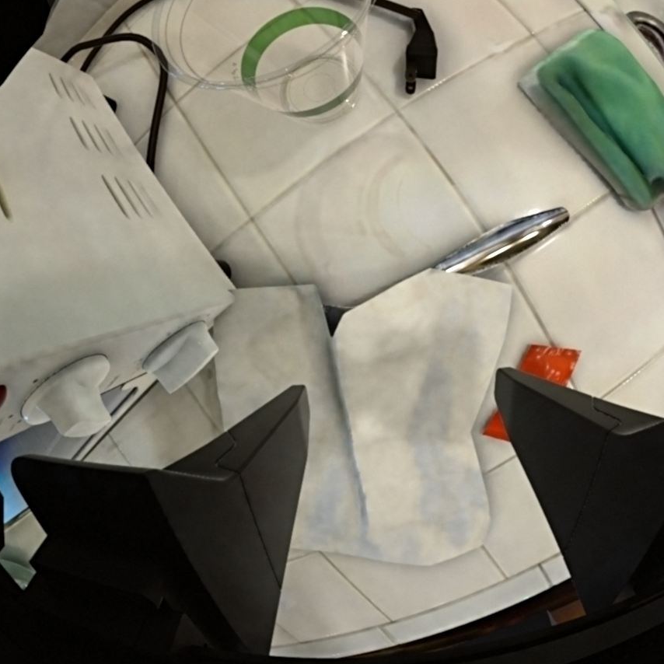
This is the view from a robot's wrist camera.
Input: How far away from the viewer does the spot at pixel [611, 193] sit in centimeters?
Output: around 18.0 cm
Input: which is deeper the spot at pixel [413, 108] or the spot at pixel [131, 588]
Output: the spot at pixel [413, 108]
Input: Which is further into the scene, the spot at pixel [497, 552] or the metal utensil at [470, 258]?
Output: the spot at pixel [497, 552]
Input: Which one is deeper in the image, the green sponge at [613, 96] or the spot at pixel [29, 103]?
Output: the green sponge at [613, 96]
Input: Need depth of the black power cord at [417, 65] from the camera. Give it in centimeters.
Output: around 17.8 cm
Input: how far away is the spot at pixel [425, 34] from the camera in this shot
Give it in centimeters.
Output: around 16.9 cm
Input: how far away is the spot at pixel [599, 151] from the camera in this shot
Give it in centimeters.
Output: around 16.6 cm
